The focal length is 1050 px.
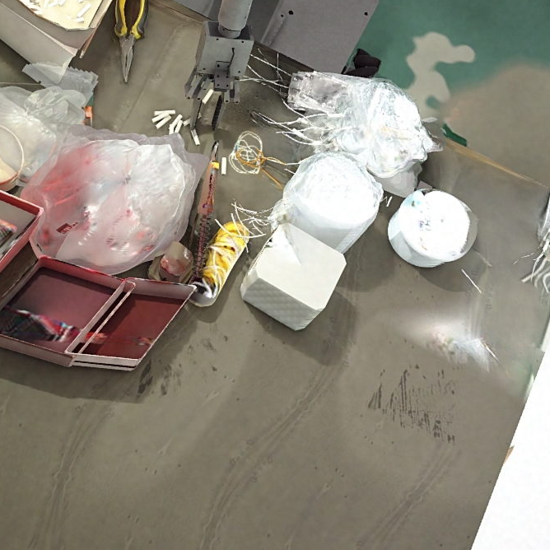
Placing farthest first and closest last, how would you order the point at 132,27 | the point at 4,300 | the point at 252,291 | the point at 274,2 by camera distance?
the point at 274,2 > the point at 132,27 > the point at 252,291 > the point at 4,300

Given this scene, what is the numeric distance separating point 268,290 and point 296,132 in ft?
1.153

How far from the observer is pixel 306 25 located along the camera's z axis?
2.642 m

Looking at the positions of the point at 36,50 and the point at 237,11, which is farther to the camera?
the point at 36,50

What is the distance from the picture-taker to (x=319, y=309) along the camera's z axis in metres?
1.755

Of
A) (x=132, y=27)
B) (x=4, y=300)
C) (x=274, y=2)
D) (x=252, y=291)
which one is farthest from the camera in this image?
(x=274, y=2)

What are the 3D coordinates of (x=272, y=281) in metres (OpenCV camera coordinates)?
(-0.003, 0.010, 1.749)

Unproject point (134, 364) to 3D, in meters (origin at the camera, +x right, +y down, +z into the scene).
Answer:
(-0.229, 0.146, 1.717)

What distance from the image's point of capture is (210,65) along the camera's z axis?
1780 millimetres

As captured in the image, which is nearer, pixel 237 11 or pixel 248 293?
pixel 237 11

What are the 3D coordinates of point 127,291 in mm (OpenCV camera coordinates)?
(-247, 28, 1763)

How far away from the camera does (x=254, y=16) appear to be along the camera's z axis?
241.3 centimetres

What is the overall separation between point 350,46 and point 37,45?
102.8cm

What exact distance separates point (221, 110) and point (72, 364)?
523 millimetres

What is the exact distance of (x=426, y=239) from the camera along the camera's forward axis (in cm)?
189.5

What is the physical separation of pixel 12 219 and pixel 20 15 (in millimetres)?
362

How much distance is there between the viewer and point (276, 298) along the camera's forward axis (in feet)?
5.867

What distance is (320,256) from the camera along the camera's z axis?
178.7 centimetres

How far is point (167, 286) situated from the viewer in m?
1.755

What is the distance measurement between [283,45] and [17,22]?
92.1 centimetres

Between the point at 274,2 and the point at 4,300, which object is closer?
the point at 4,300

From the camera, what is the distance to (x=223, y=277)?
1.811m

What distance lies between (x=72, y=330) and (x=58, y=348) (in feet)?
0.127
